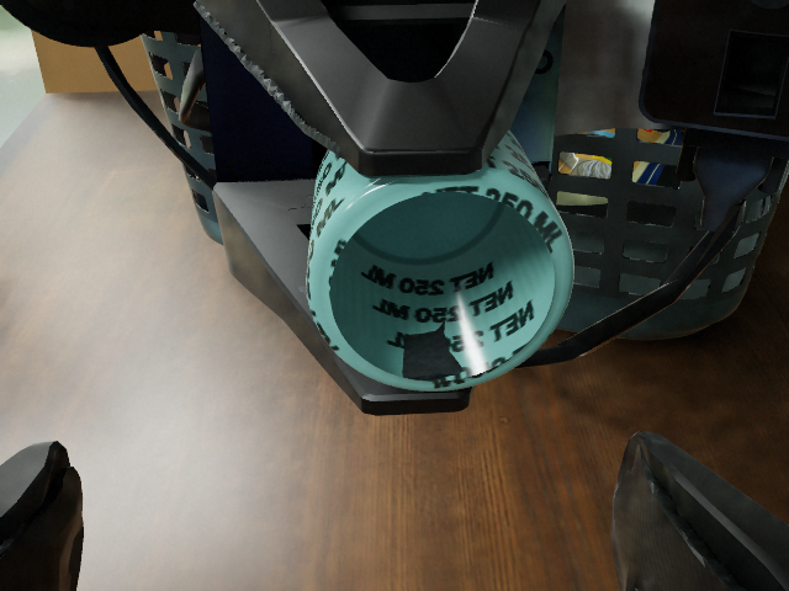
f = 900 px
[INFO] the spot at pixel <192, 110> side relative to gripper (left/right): Left.
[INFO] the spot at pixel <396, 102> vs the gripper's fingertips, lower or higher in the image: Higher.
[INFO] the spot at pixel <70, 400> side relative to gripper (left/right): Left.
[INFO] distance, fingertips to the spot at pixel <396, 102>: 44 mm.
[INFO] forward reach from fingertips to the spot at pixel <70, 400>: 313 mm.
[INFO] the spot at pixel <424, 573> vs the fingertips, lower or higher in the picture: Lower.
